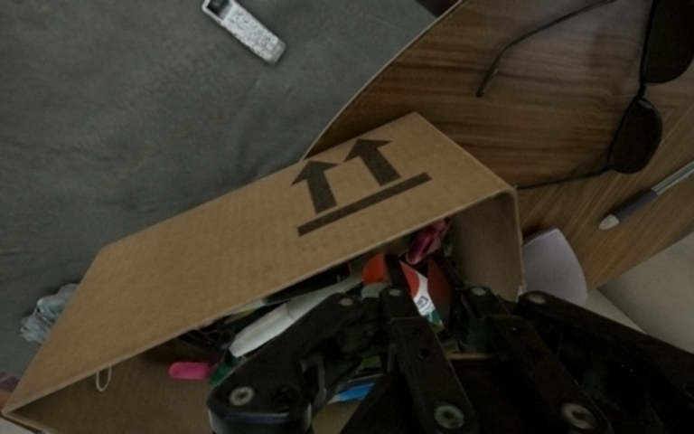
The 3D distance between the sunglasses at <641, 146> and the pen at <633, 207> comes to 0.095 meters.
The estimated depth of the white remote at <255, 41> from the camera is 0.581 meters.
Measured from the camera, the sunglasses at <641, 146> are 0.260 meters away.
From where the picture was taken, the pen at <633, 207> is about 0.326 meters away.
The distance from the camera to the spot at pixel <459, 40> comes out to 0.204 meters.
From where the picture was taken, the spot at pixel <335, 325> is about 0.105 meters away.
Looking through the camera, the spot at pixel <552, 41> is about 0.220 meters away.
